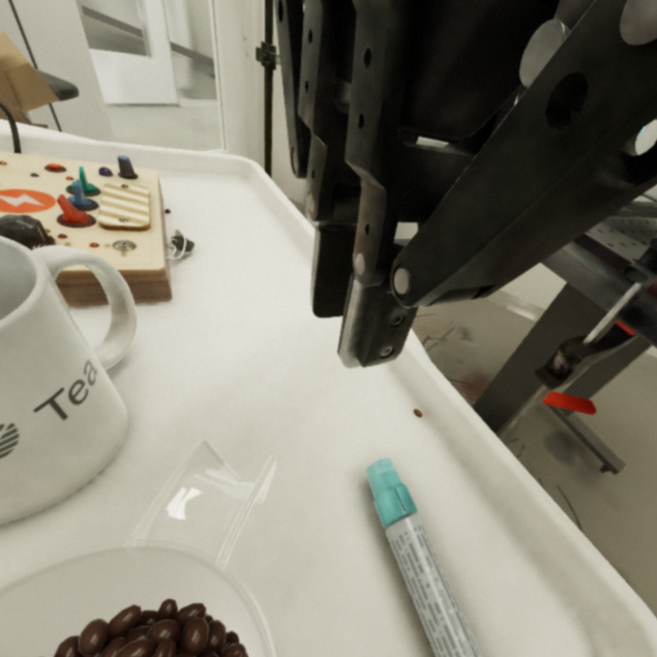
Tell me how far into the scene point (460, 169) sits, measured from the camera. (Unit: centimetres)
6.9 cm.

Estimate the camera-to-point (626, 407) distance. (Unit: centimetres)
Roughly 121.3 cm from the viewpoint.

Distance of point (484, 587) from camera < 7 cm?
No

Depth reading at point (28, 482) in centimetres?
It's 15.7 cm away.

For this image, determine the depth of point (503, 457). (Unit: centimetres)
Roughly 17.4 cm from the viewpoint.

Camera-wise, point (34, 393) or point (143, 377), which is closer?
Point (34, 393) is closest.

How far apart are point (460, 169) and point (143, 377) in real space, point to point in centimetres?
It's about 22.9 cm.

